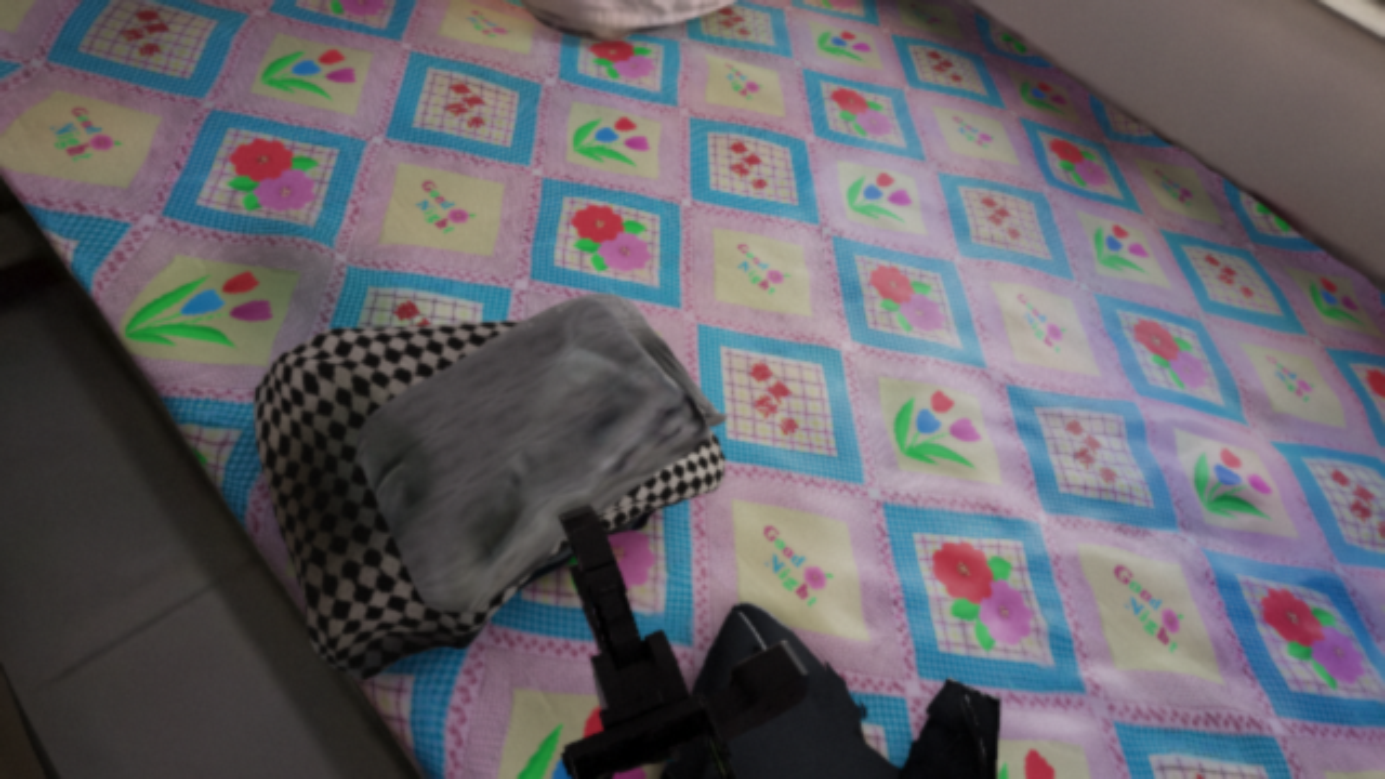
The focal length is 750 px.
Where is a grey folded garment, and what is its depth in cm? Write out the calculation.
Position in the image: (570, 410)
Edges: (393, 536), (659, 337)
Apparent size = sqrt((659 - 393)^2 + (536 - 337)^2) = 332 px
Physical size ≈ 31.4 cm
Distance from the camera = focal length * physical size / apparent size = 750 * 31.4 / 332 = 70.9 cm
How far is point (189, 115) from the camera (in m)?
1.074
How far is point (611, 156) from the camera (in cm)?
123.6
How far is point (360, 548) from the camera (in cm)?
68.6
